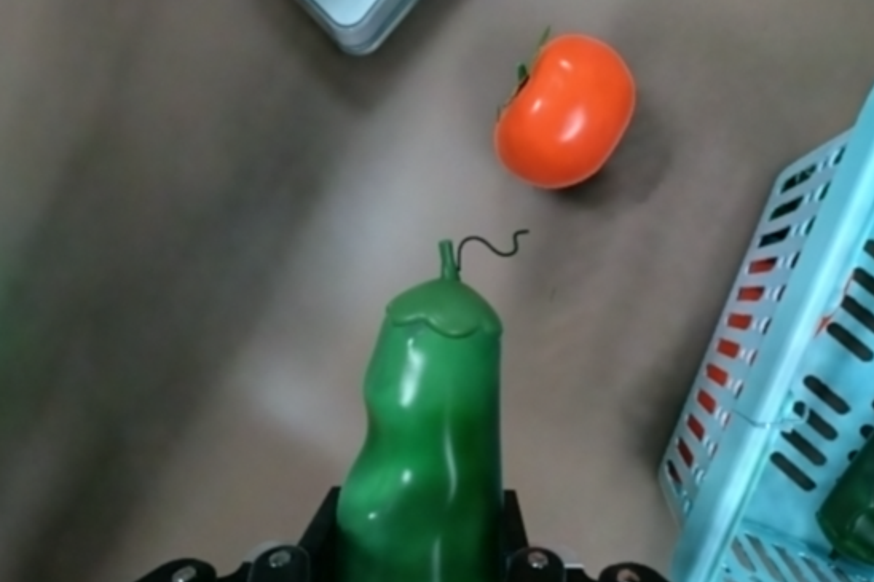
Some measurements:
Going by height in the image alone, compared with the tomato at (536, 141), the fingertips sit lower.
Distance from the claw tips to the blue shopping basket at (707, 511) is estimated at 11.1 cm.
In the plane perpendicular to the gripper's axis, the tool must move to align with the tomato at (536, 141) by 5.3 cm to the right and 15.3 cm up.
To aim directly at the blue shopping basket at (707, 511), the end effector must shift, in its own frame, down.
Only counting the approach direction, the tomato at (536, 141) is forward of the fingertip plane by 10.5 cm.
